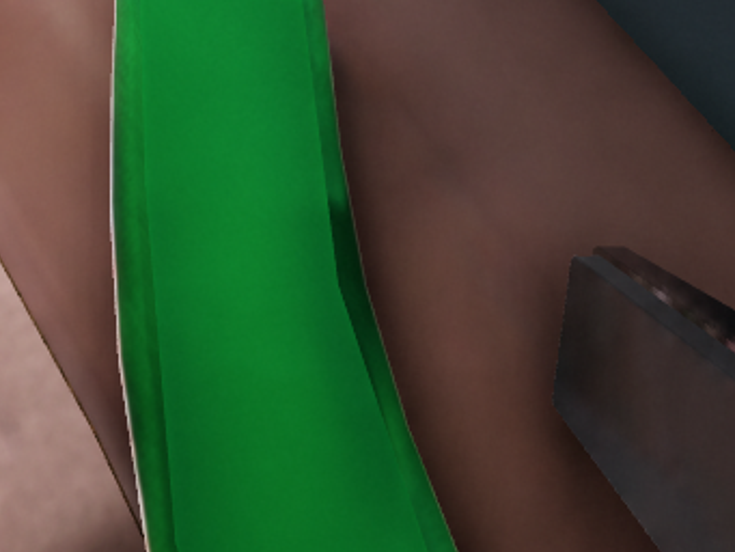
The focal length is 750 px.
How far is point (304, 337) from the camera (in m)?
0.08
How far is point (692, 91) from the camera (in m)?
0.11
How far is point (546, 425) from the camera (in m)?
0.10
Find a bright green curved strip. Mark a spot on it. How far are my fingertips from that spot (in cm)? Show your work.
Where the fingertips would meet: pixel (249, 332), depth ≈ 8.5 cm
Bright green curved strip: pixel (315, 447), depth ≈ 7.8 cm
Ahead = object depth - fingertip depth = 7.8 - 8.5 = -0.7 cm
Right of the fingertips ≈ 0.8 cm
Down from the fingertips ≈ 1.1 cm
Distance = √(ahead² + right² + down²) = √((-0.7)² + 0.8² + 1.1²) = 1.5 cm
